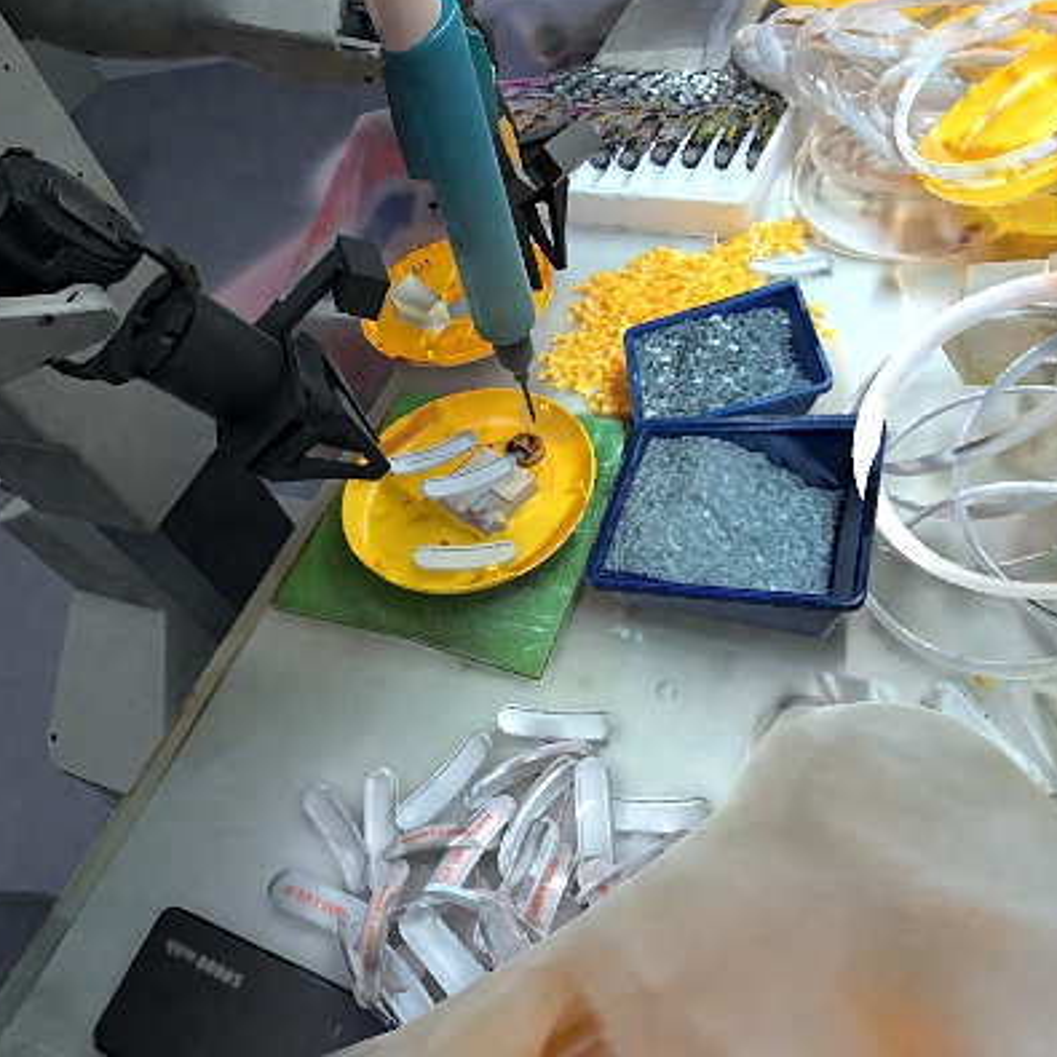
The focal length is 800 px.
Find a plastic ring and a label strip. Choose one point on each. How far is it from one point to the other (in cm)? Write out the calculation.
Plastic ring: pixel (948, 325), depth ~ 47.4 cm
Label strip: pixel (424, 809), depth ~ 47.5 cm
Offset in the image plane ~ 42.5 cm
Depth offset = 47.5 - 47.4 = 0.1 cm
Straight-line distance = sqrt(offset in the image plane**2 + depth offset**2) = sqrt(42.5**2 + 0.1**2) = 42.5 cm
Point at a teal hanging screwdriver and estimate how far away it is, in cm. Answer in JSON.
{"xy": [437, 151], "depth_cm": 34.6}
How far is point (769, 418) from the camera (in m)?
0.531
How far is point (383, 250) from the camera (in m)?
1.834
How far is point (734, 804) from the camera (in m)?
0.340
